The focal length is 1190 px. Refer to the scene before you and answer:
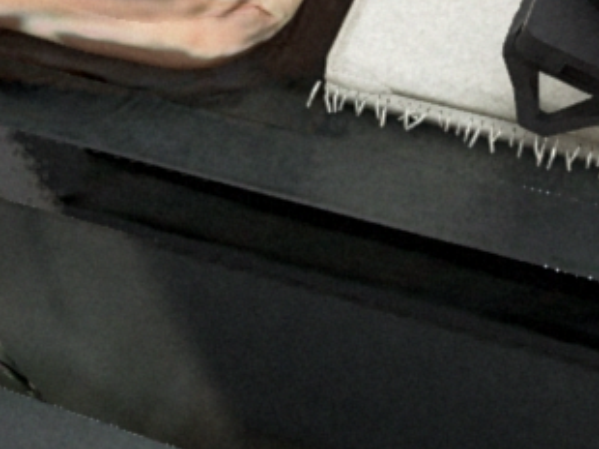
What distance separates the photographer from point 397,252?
1.784 ft

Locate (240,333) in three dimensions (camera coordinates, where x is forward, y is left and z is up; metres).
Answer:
(0.773, 0.037, -0.069)

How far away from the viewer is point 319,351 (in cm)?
74.7

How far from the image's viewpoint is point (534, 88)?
0.479 m

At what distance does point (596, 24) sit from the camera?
42.0 cm

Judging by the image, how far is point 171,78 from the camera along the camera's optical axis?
614 millimetres

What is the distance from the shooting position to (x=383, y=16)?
0.586m

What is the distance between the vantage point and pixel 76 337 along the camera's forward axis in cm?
90.4

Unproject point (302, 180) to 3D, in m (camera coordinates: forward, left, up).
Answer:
(0.545, -0.002, 0.020)

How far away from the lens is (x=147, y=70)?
61.9cm

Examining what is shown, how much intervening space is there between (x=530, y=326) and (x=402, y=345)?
0.146 meters

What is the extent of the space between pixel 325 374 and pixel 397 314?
5.19 inches

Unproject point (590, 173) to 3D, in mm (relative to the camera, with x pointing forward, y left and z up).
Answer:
(547, -136, 24)

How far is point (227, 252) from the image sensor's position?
0.614 m
